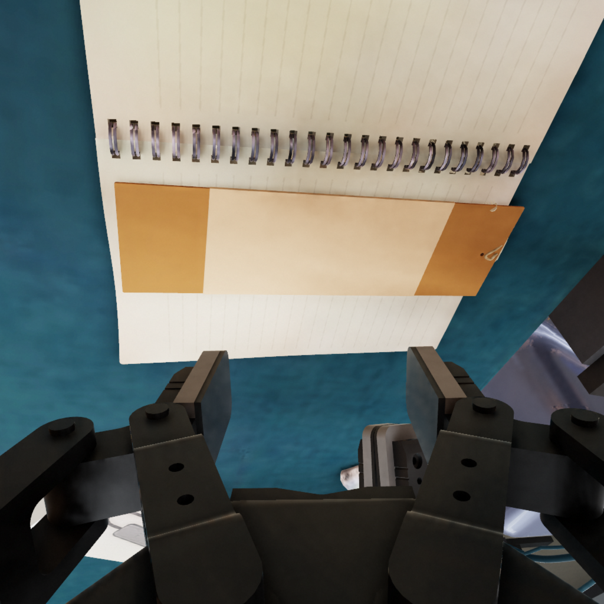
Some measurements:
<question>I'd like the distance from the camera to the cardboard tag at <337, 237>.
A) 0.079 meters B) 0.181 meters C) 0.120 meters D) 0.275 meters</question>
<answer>D</answer>
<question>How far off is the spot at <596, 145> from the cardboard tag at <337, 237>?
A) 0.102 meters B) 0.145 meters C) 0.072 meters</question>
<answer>B</answer>
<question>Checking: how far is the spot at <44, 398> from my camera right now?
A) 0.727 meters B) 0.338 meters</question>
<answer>B</answer>
